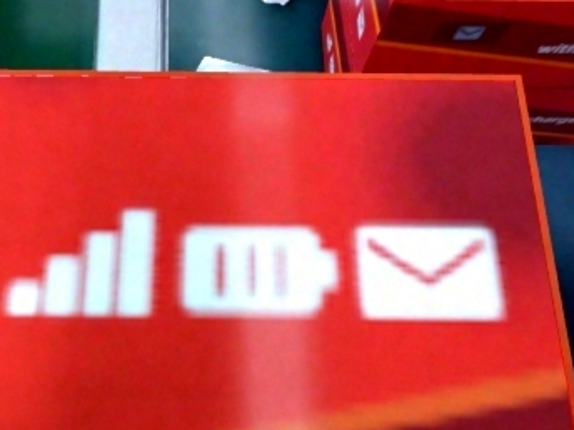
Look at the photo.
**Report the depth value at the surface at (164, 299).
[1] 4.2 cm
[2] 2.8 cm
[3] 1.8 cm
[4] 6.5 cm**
[4] 6.5 cm

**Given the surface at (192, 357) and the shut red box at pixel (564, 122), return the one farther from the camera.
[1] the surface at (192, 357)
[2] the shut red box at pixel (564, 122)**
[2] the shut red box at pixel (564, 122)

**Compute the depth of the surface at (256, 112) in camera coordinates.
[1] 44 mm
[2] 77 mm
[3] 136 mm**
[2] 77 mm

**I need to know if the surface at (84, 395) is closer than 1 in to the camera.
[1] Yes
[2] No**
[2] No

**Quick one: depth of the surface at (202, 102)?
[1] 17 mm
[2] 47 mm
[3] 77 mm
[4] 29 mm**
[3] 77 mm

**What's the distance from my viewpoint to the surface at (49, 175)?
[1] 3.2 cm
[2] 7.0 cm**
[2] 7.0 cm

